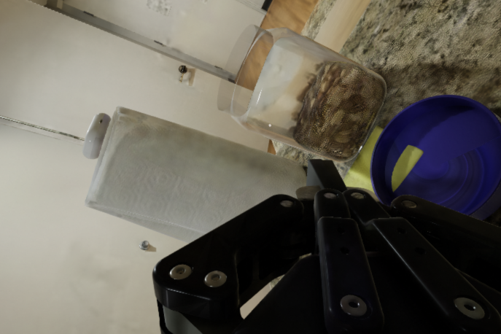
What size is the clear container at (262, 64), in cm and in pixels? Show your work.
Physical span ≈ 20.1 cm
Opposite edges: (227, 60), (371, 128)
Span in pixels = sqrt((371 - 227)^2 + (128 - 60)^2) = 159 px
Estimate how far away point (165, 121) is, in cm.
42.2
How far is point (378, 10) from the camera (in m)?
0.44
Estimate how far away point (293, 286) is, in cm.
8.3
